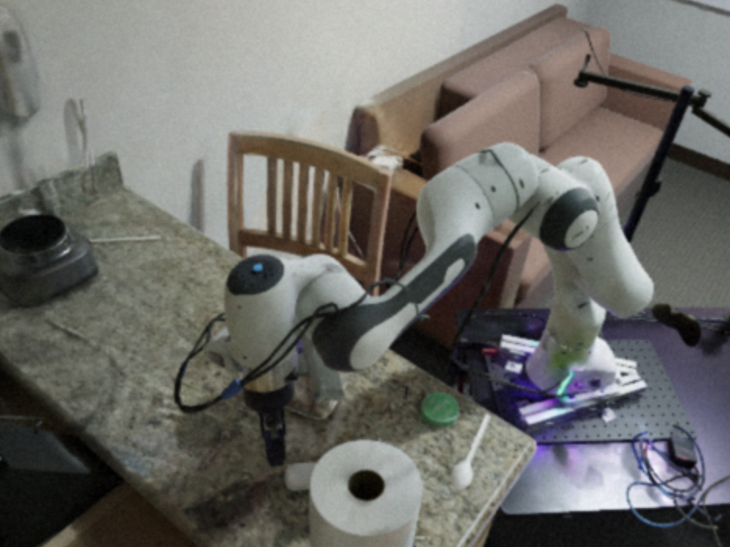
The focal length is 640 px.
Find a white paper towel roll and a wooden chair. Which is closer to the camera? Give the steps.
White paper towel roll: at (365, 544), depth ≈ 73.5 cm
Wooden chair: at (276, 144), depth ≈ 175.4 cm
Compare the depths: 73.5 < 175.4
Closer to the camera: white paper towel roll
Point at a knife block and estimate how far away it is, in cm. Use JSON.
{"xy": [30, 462], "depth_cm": 98.8}
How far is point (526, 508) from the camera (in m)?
1.32
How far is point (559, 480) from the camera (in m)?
1.38
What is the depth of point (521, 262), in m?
2.20
